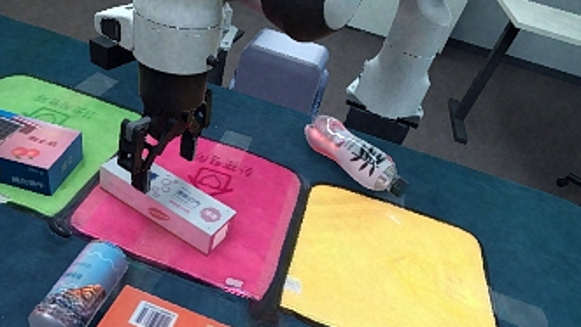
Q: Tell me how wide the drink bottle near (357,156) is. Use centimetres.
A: 5.8
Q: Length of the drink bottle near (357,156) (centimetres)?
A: 18.3
